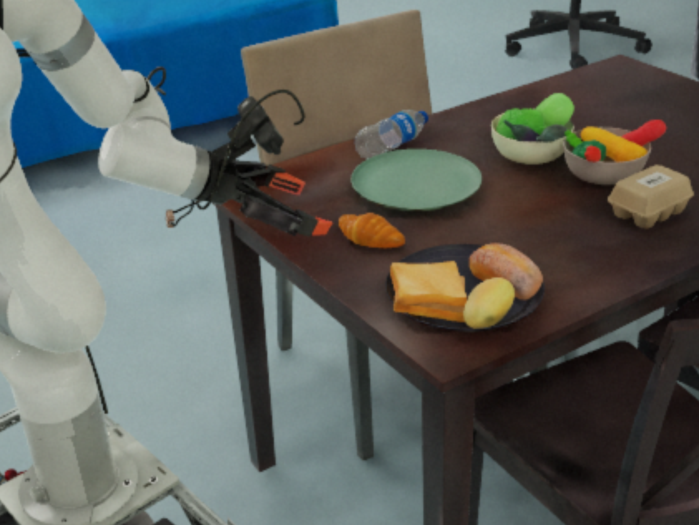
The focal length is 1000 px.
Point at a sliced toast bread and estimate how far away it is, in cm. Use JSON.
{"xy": [427, 281], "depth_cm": 163.9}
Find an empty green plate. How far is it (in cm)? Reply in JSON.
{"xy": [386, 186], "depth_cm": 203.6}
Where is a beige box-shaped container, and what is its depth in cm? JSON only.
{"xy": [650, 191], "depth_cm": 181.7}
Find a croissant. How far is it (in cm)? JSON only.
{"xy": [372, 225], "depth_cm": 183.5}
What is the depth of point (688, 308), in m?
2.186
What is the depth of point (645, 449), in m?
1.504
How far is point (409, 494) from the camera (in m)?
2.354
